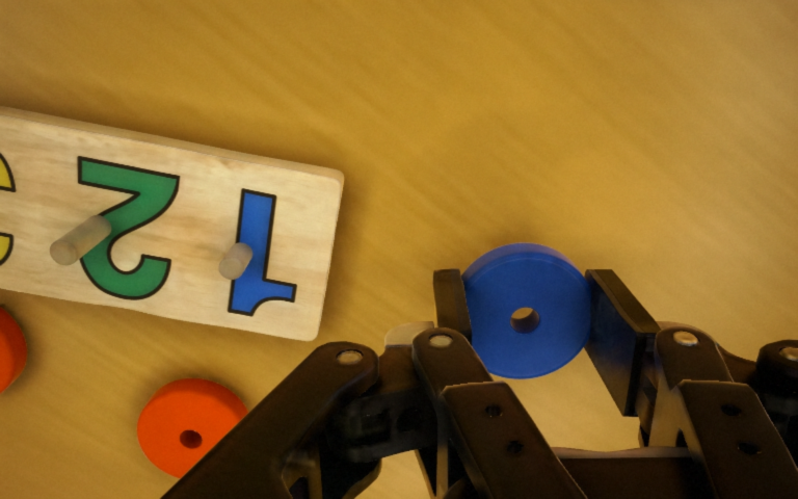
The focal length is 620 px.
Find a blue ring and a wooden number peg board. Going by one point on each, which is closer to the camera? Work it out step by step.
Blue ring: at (498, 282), depth ≈ 15.7 cm
Wooden number peg board: at (276, 229), depth ≈ 17.8 cm
Comparison: 15.7 < 17.8
Answer: blue ring
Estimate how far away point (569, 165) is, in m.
0.183
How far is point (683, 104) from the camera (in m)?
0.176
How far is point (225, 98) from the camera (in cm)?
17.7
